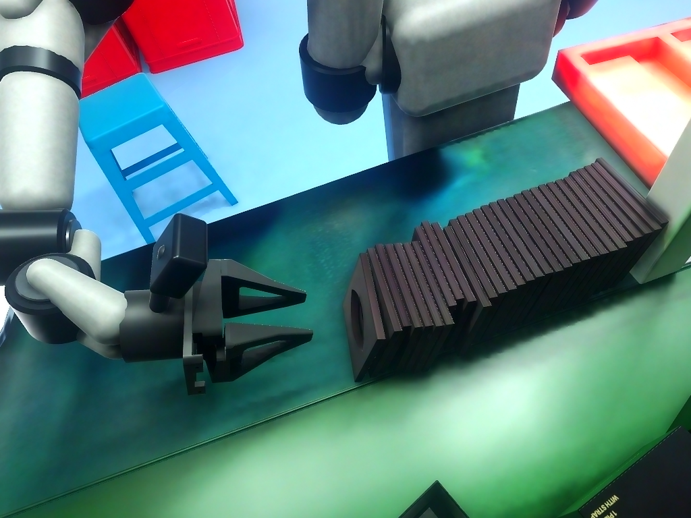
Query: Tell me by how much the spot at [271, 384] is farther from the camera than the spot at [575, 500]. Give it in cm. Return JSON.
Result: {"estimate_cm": 9}
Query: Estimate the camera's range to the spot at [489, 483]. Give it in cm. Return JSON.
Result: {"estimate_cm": 36}
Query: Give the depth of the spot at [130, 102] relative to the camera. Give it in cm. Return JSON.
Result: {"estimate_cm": 145}
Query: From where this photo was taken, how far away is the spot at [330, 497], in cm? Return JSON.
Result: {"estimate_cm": 37}
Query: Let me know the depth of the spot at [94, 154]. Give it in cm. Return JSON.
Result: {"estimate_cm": 139}
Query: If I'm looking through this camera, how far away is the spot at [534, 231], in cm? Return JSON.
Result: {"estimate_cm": 39}
